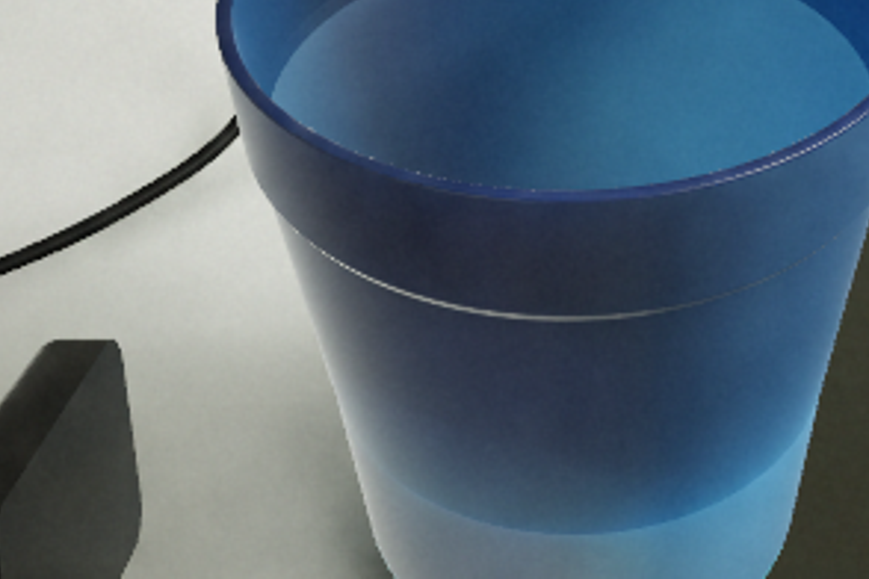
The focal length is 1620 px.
Question: am I lined up on point column 503, row 574 to within 2 cm
True or false?
Answer: False

Question: Is point column 140, row 562 less than 20 cm from where the fingers end? True or false?
Answer: True

Question: Please estimate how far point column 503, row 574 lies ahead of the gripper tips along its pointing axis. In centimetres, please.
Answer: 0.9 cm

Question: What left/right and up/down correction puts point column 489, row 78 dead ahead of the jaws, in centimetres?
Answer: 1.2 cm left; 2.0 cm up

Question: Is the gripper going to be short of point column 489, row 78 even after moving 2 cm in the direction it points? True or false?
Answer: True

